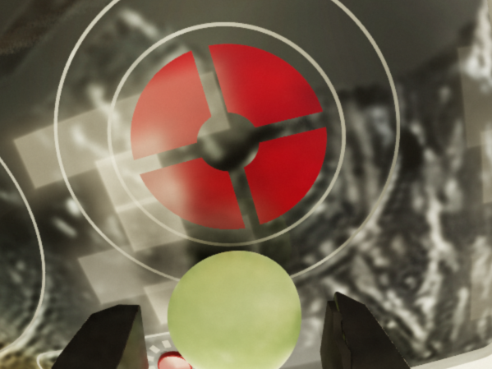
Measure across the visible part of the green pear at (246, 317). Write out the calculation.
True size ≈ 3.3 cm
Edges: (167, 317), (301, 317)
Size in the image = 301 - 167 = 134 px
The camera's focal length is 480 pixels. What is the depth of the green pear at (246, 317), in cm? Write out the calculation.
Depth = focal length * true size / size in the image = 480 * 3.3 / 134 = 11.8 cm
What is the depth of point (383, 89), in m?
0.11
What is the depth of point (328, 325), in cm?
12.2
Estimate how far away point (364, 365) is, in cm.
9.7
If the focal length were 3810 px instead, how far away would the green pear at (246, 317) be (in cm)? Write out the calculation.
Depth = focal length * true size / size in the image = 3810 * 3.3 / 134 = 93.8 cm
